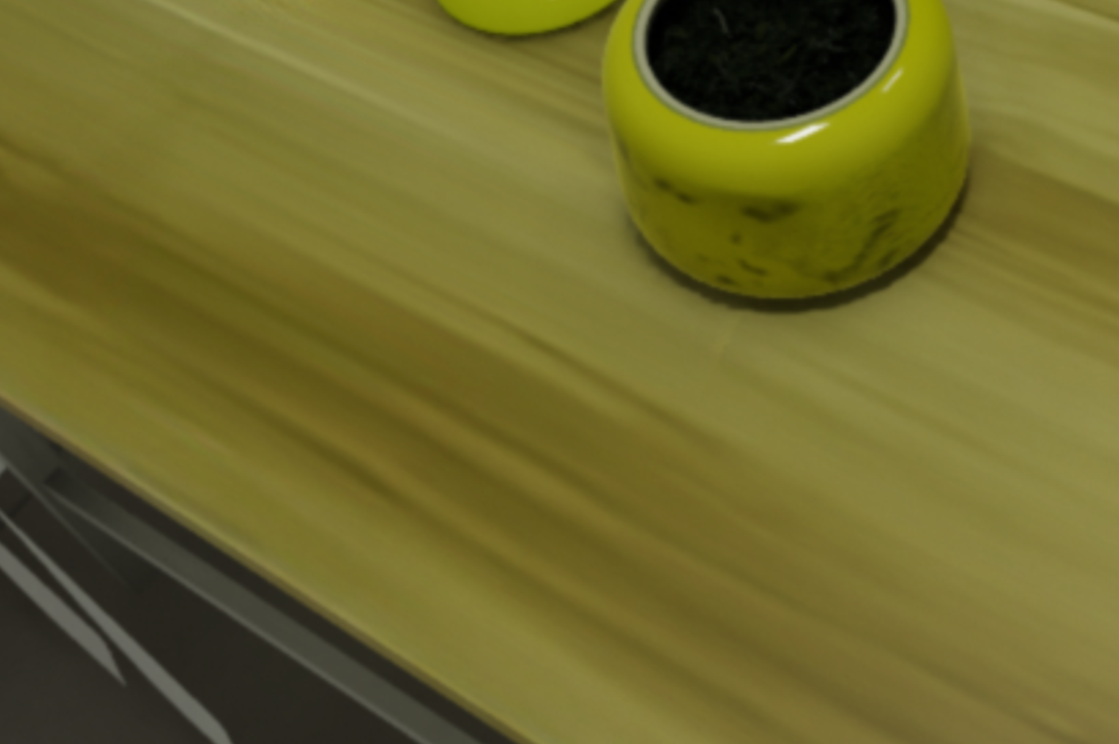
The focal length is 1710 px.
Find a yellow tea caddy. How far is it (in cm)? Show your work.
Position in the image: (712, 201)
Endpoints: (612, 143), (959, 74)
Span in the image = √((959 - 612)² + (143 - 74)²) = 354 px
Real span ≈ 12.1 cm
Depth = focal length × real span / span in the image = 1710 × 12.1 / 354 = 58.4 cm
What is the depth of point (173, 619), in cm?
143.0
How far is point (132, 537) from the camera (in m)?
1.260
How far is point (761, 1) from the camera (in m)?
0.624
